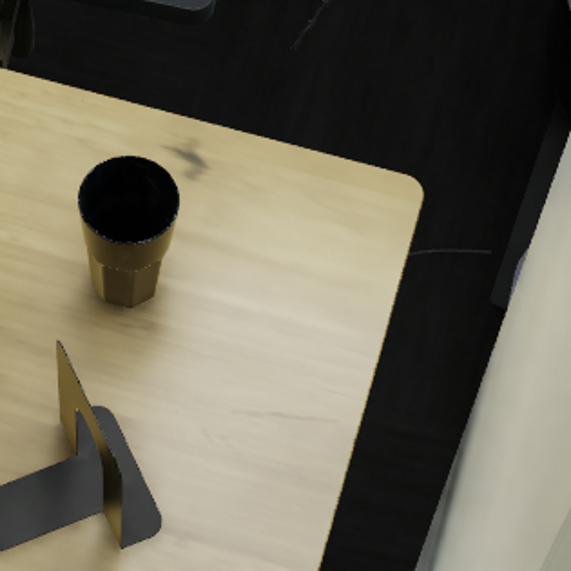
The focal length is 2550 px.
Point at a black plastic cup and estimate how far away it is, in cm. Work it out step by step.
Position in the image: (144, 207)
Edge pixels: (83, 232), (173, 232)
Size in pixels = 173 − 83 = 90 px
Real size ≈ 6.8 cm
Depth = focal length × real size ÷ size in pixels = 2550 × 6.8 ÷ 90 = 192.7 cm
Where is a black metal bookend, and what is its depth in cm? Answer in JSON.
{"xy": [31, 508], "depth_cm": 195.2}
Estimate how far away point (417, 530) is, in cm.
271.8
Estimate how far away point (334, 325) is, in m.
2.024
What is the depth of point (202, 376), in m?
2.004
